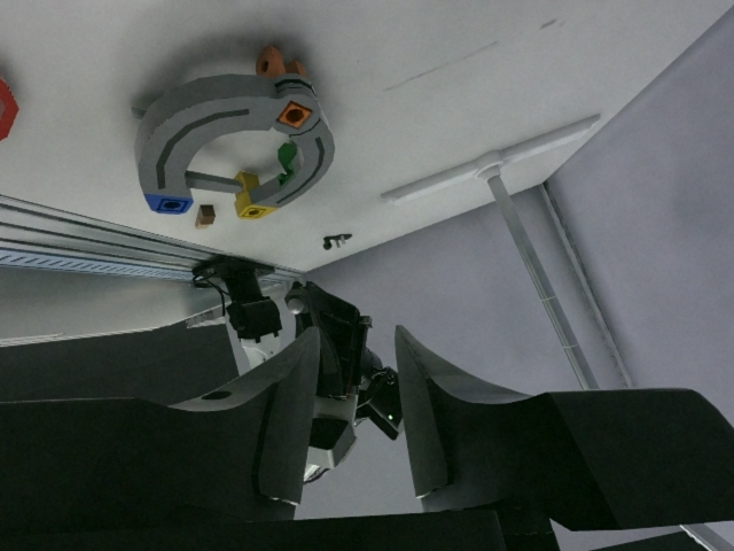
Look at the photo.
How far is the surface at (x=586, y=264) located from the surface at (x=372, y=62)?
Answer: 779 mm.
Tell me whether the surface at (x=233, y=393) is closer to the camera than the surface at (x=139, y=196).
Answer: Yes.
What distance is the surface at (x=697, y=308) from the camera at?
Answer: 478 mm.
Give me the depth of the surface at (x=124, y=43).
Answer: 158 mm.
I want to know how far the surface at (x=372, y=62) is from the camera.
Answer: 222 mm.
depth from camera for the surface at (x=562, y=300)
Answer: 764 mm.
Work out how far the surface at (x=586, y=264) is from the camera's viewpoint.
Answer: 733 mm.
